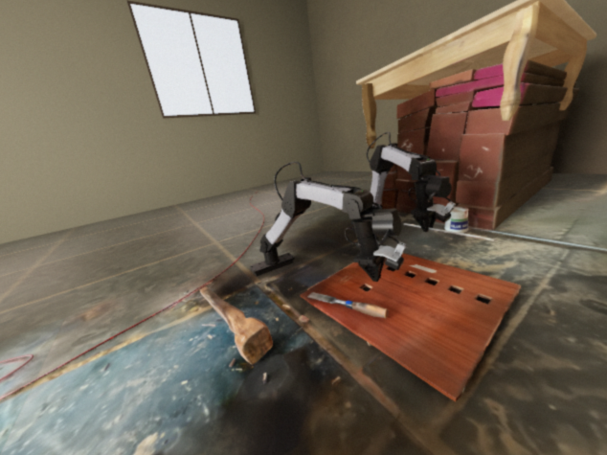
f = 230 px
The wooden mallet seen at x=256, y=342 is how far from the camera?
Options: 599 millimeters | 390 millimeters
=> 599 millimeters
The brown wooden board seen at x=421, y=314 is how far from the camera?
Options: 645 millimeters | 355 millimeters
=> 645 millimeters
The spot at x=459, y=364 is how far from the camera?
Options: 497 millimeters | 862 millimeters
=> 497 millimeters
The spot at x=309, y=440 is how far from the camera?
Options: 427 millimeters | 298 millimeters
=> 427 millimeters
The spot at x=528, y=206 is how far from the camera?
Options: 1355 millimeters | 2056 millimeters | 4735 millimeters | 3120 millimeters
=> 1355 millimeters
